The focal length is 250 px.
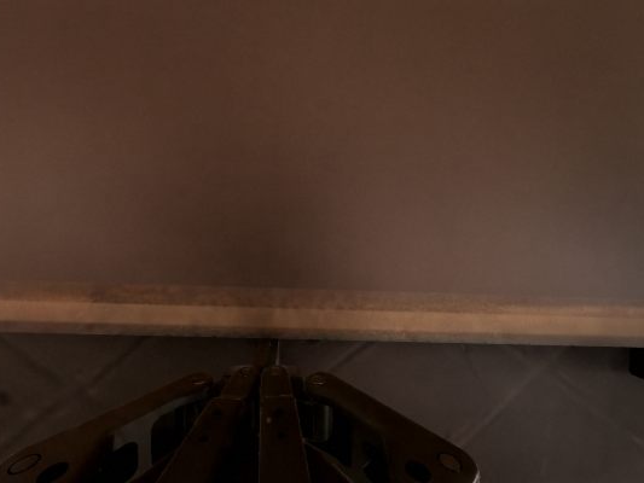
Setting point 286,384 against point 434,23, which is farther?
point 434,23

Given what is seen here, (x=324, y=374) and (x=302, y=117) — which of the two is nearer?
(x=324, y=374)

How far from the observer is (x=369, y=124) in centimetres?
15.3

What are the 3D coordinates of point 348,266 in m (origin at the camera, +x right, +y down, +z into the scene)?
(0.014, 0.015, 0.150)

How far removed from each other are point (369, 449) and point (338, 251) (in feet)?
0.294

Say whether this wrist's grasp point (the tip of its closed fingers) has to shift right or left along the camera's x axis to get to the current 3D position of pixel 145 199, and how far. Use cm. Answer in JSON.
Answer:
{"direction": "left", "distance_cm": 6.9}

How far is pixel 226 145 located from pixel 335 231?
8.1 cm

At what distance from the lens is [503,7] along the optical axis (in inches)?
6.50

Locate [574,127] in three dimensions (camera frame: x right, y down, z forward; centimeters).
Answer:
(15.3, -7.0, 17.0)

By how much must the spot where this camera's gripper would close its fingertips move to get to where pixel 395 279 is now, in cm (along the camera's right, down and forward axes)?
(7.4, -4.5, 0.3)

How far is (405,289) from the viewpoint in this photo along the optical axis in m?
0.154

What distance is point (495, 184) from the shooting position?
0.163 m

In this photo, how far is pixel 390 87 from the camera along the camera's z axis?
6.09 inches

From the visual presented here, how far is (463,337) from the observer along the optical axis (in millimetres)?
159

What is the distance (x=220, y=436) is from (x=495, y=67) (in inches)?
9.02

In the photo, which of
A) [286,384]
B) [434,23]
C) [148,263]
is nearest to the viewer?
[286,384]

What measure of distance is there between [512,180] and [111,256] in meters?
0.240

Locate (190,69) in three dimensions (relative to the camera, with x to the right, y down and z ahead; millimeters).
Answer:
(-77, -100, 139)

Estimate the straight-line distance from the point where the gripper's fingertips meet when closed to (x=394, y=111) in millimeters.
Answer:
163

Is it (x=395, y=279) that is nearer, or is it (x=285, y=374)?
(x=285, y=374)

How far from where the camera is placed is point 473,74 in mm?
162

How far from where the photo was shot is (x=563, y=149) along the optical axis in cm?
16.9

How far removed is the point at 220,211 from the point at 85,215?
0.076 metres

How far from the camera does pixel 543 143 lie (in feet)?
0.549

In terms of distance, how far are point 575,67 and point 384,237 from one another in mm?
159

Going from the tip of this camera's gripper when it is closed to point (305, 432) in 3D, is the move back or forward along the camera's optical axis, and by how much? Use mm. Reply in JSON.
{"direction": "back", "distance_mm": 52}

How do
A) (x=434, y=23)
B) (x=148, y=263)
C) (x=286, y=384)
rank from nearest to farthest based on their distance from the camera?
(x=286, y=384), (x=148, y=263), (x=434, y=23)
